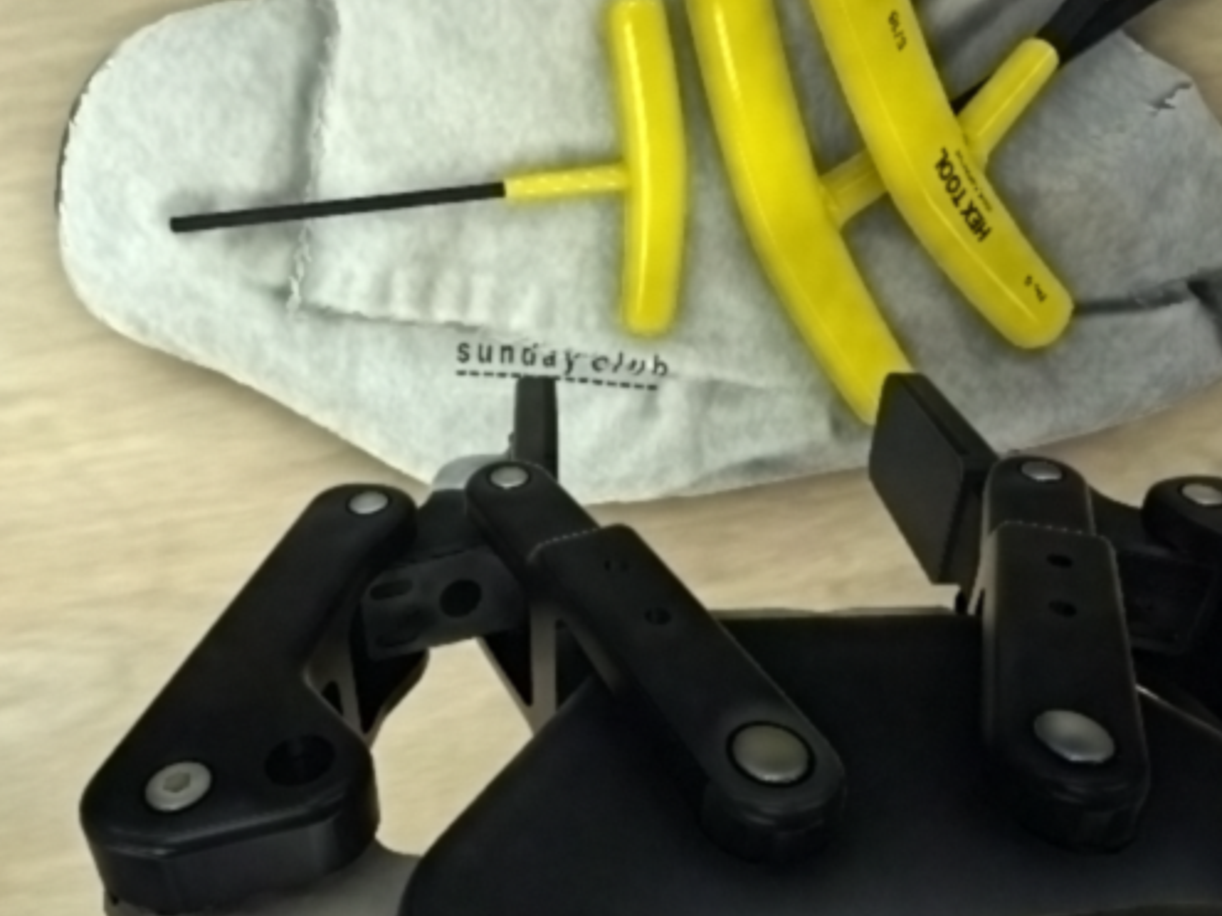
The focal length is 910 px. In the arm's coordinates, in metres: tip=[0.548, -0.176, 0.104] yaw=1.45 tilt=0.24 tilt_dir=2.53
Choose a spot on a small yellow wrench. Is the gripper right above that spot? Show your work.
Small yellow wrench: pixel (657, 132)
Going straight down, the gripper lands at: (619, 348)
Error right in the picture ≈ 0.006 m
Error up in the picture ≈ 0.053 m
Picture right, in the arm's axes = (cos(yaw), sin(yaw)) = (cos(1.45), sin(1.45)) = (0.121, 0.993)
Picture up, in the arm's axes = (-sin(yaw), cos(yaw)) = (-0.993, 0.121)
Move = error right × picture right + error up × picture up = 0.006 × (0.121, 0.993) + 0.053 × (-0.993, 0.121) = (-0.052, 0.012) m
Target = tip + move = (0.548, -0.176) + (-0.052, 0.012) = (0.496, -0.164) m
Distance to move = √((-0.052)² + 0.012²) = 0.053 m
Lined up (within 0.02 m)? 0.053 ≥ 0.02, so no
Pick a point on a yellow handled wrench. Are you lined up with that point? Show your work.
Yellow handled wrench: pixel (875, 33)
Going straight down, the gripper lands at: (619, 348)
Error right in the picture ≈ 0.052 m
Error up in the picture ≈ 0.072 m
Picture right, in the arm's axes = (cos(yaw), sin(yaw)) = (cos(1.45), sin(1.45)) = (0.121, 0.993)
Picture up, in the arm's axes = (-sin(yaw), cos(yaw)) = (-0.993, 0.121)
Move = error right × picture right + error up × picture up = 0.052 × (0.121, 0.993) + 0.072 × (-0.993, 0.121) = (-0.065, 0.060) m
Target = tip + move = (0.548, -0.176) + (-0.065, 0.060) = (0.483, -0.116) m
Distance to move = √((-0.065)² + 0.060²) = 0.088 m
Lined up (within 0.02 m)? 0.088 ≥ 0.02, so no
